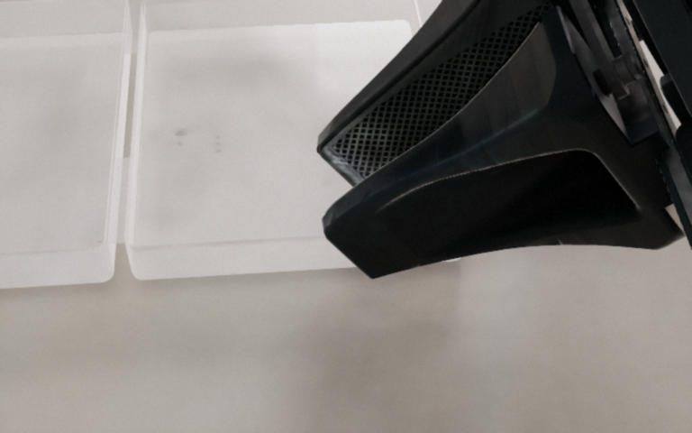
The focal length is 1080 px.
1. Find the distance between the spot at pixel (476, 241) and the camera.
Around 24.5 centimeters.
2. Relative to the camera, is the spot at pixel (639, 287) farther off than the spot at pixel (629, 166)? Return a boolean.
True
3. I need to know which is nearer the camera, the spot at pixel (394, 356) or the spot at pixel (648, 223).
The spot at pixel (648, 223).
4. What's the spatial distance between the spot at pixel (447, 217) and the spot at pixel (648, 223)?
Around 4.4 centimeters.
